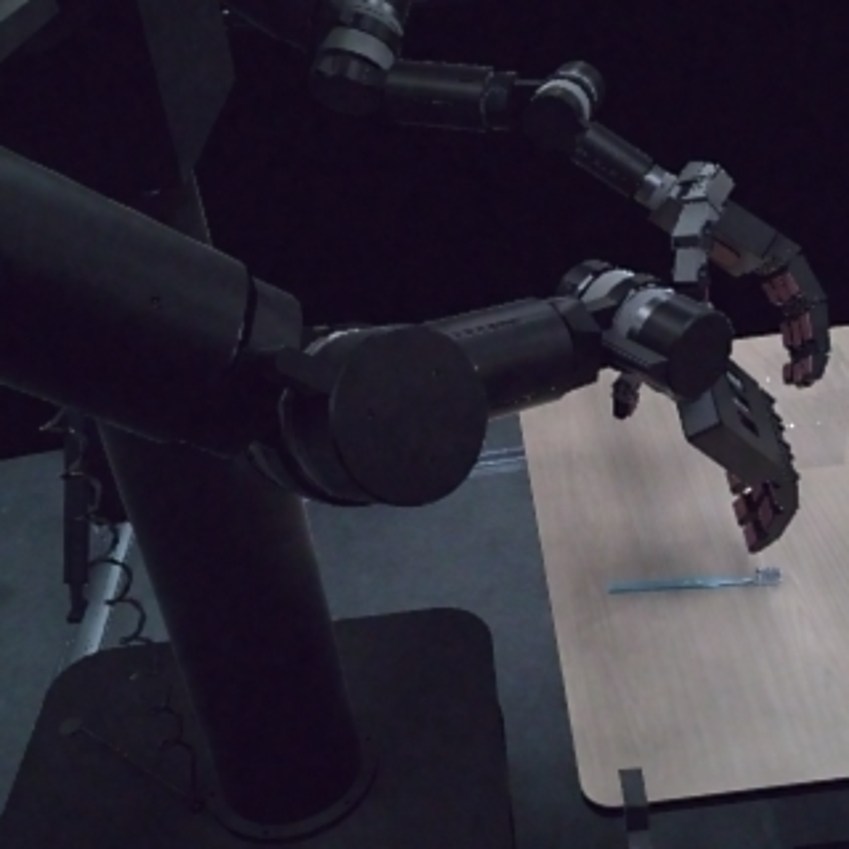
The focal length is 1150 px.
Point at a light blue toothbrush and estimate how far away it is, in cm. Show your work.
Location: (762, 577)
Endpoints: (607, 585), (779, 576)
Size in the image = √((779 - 607)² + (585 - 576)²) = 172 px
Actual size ≈ 18.1 cm
Distance = focal length × actual size / size in the image = 1150 × 18.1 / 172 = 121.0 cm
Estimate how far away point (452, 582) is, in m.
2.25
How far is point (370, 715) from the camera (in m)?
1.43
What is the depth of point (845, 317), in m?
2.70
